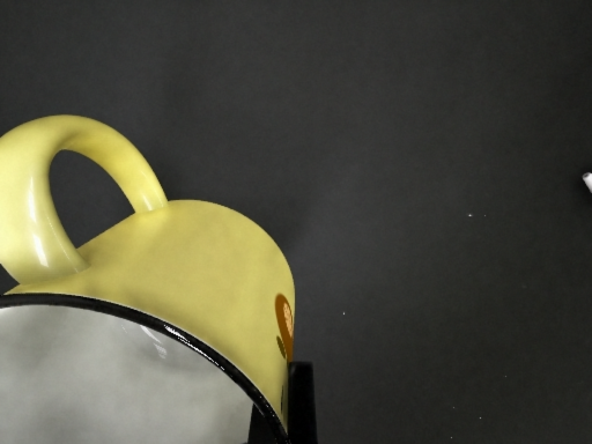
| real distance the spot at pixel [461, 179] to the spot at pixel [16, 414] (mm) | 215 |
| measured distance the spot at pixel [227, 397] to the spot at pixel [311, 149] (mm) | 125 |
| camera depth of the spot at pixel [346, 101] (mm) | 183 |
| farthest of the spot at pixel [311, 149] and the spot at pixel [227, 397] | spot at pixel [311, 149] |
